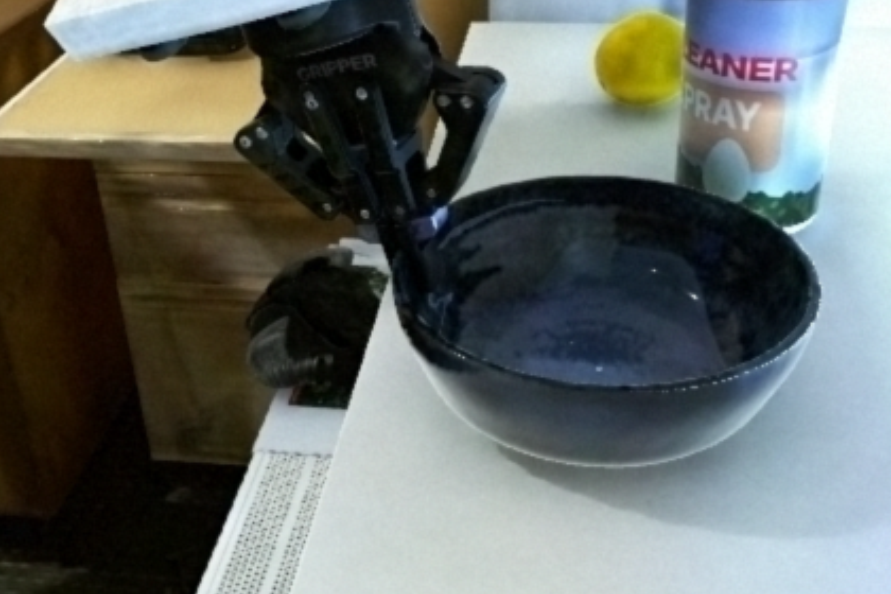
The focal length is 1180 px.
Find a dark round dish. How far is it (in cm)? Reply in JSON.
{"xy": [565, 348], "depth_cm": 56.7}
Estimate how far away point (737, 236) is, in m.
0.57
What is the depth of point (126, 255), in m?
1.45
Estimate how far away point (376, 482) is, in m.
0.51
